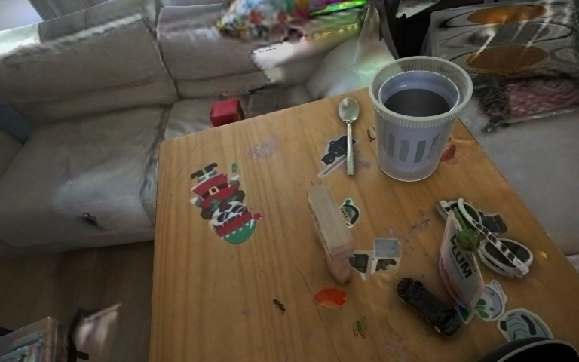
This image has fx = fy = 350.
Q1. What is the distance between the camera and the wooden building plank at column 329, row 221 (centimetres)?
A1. 34.5

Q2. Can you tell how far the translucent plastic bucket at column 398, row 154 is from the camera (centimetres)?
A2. 45.5

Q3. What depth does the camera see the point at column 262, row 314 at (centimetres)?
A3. 42.1

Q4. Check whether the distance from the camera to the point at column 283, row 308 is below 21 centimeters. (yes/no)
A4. No.

